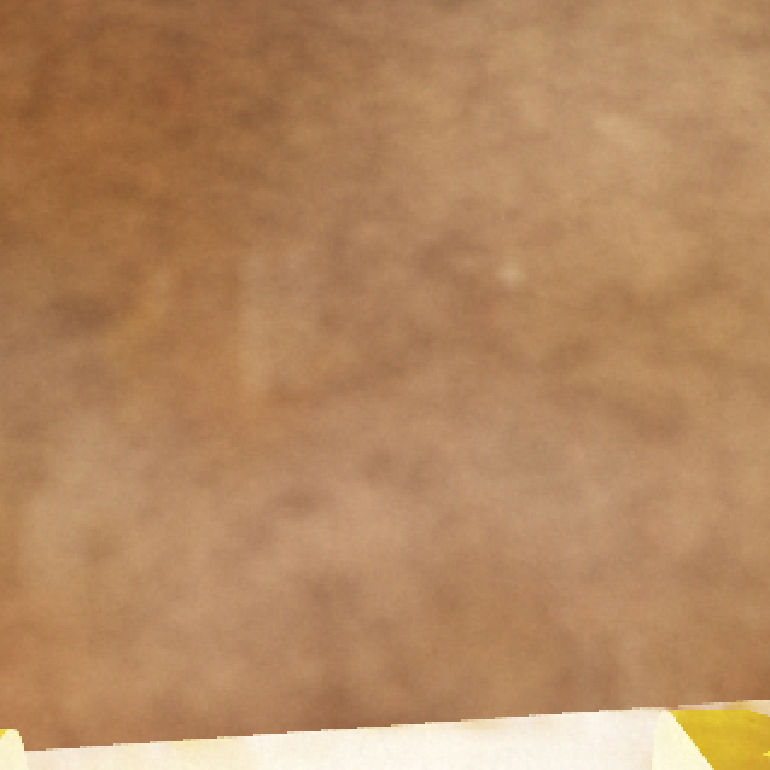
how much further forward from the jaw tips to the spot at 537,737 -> 0.015 meters forward.
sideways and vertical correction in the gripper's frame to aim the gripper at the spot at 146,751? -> It's 0.015 meters left and 0.011 meters down.
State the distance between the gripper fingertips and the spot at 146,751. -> 0.023 meters, roughly.
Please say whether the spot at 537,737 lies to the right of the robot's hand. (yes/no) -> yes
